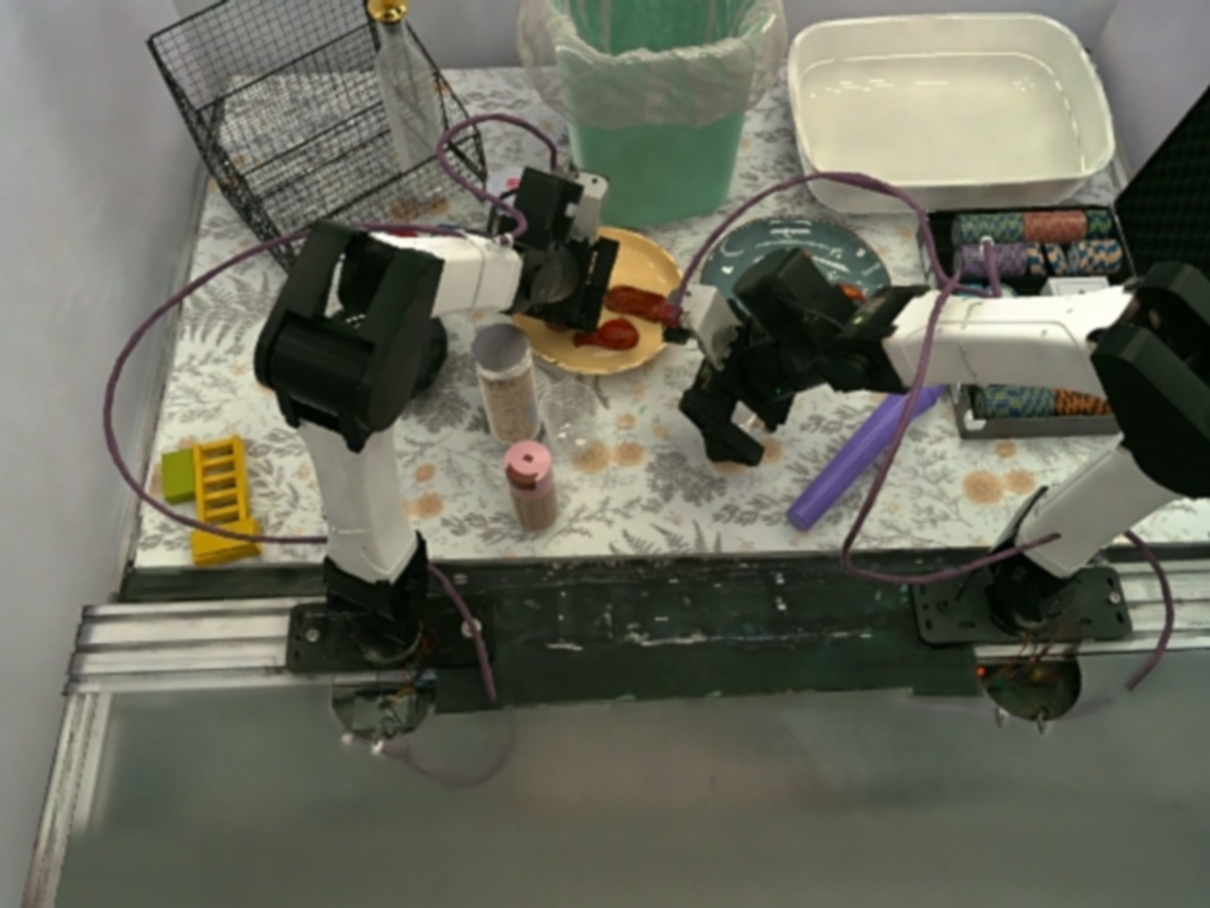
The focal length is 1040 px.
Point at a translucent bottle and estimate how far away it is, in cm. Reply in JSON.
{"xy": [412, 116], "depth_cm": 111.7}
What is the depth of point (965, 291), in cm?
78.2
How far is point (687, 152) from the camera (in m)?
1.143
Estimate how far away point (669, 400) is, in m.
1.137
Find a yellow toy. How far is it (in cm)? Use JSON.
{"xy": [175, 484], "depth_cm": 107.9}
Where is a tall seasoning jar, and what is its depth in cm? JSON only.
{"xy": [511, 408], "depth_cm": 104.5}
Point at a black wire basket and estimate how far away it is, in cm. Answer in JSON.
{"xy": [259, 228], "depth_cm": 118.6}
